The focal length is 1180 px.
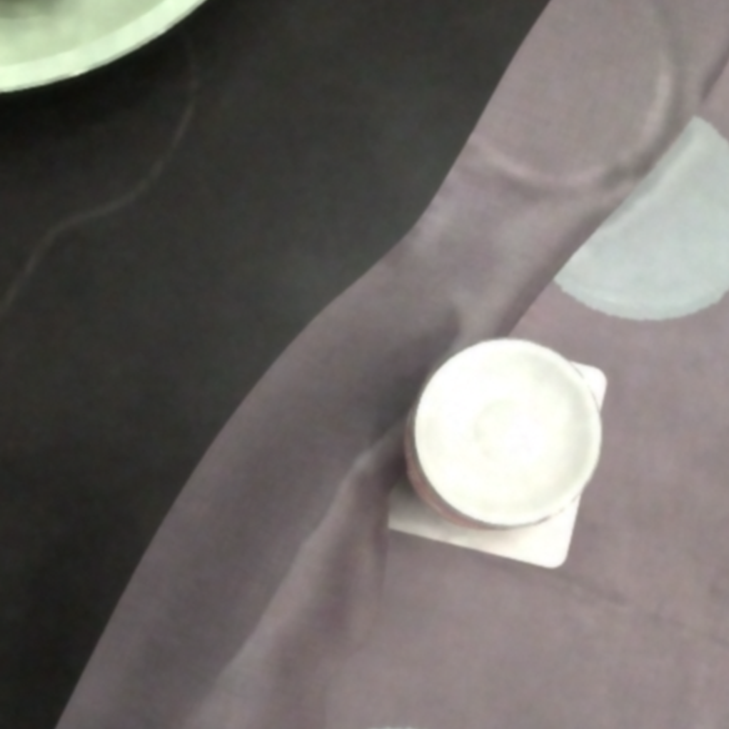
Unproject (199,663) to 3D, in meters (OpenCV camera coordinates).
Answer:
(-0.047, 0.085, 0.334)

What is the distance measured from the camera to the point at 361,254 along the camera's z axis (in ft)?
1.206

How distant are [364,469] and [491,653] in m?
0.069

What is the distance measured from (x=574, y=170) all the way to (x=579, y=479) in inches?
4.54

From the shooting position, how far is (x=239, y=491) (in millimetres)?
349

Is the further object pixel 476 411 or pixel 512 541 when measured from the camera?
pixel 512 541

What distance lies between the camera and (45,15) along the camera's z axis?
363mm

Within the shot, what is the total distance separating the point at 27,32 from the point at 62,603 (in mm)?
169

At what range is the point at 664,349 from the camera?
1.186ft

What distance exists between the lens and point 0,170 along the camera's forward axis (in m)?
0.373

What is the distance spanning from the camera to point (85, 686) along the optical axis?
1.151 ft

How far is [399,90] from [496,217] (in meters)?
0.051

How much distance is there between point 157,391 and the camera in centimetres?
36.3

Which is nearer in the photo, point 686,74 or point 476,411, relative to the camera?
point 476,411

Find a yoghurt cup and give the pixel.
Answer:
[474, 452]

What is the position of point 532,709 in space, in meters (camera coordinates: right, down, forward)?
(0.050, 0.103, 0.347)

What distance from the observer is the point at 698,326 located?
0.362 metres

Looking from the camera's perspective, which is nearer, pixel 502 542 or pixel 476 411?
pixel 476 411
